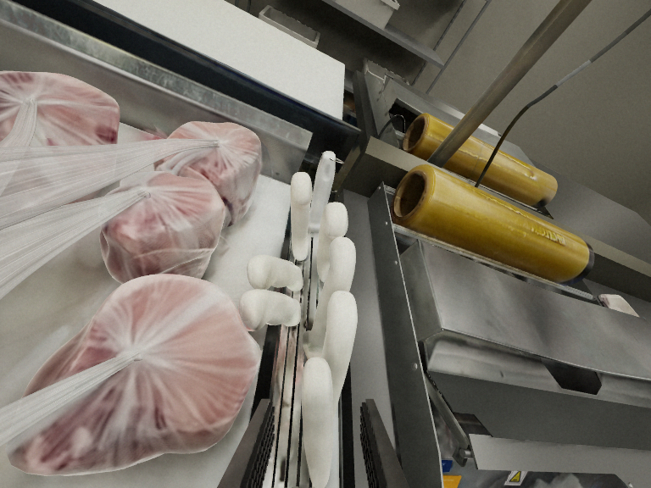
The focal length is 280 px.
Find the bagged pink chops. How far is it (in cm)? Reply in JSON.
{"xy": [188, 396], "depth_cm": 16.5}
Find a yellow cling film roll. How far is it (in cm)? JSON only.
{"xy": [472, 208], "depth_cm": 40.0}
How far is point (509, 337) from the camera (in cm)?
30.0
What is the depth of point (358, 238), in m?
0.441
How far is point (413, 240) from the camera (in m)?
0.492
